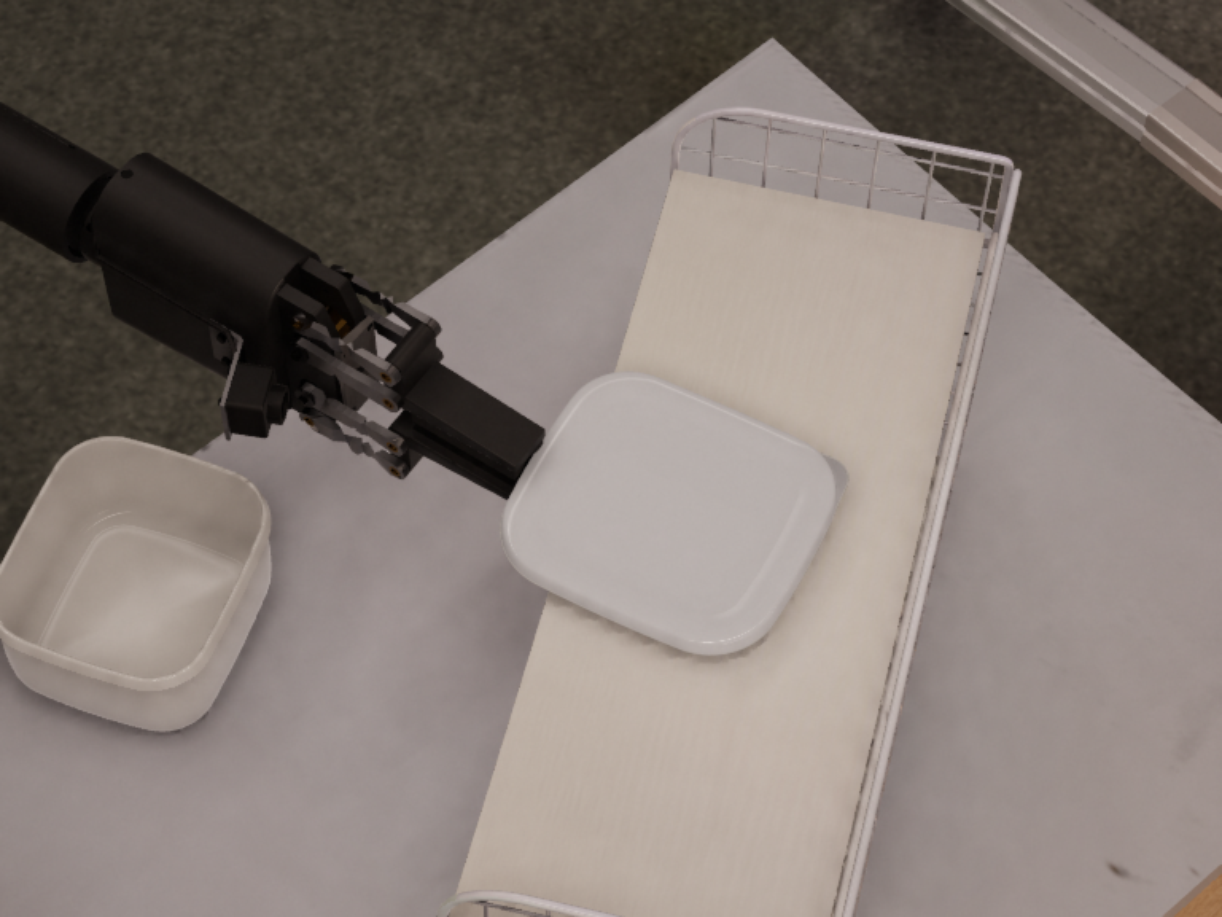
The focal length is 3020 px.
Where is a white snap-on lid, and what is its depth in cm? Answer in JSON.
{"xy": [672, 518], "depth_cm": 126.8}
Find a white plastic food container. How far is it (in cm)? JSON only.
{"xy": [148, 616], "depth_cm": 148.4}
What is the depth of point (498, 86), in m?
2.48
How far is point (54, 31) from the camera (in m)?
2.51
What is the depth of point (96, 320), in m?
2.35
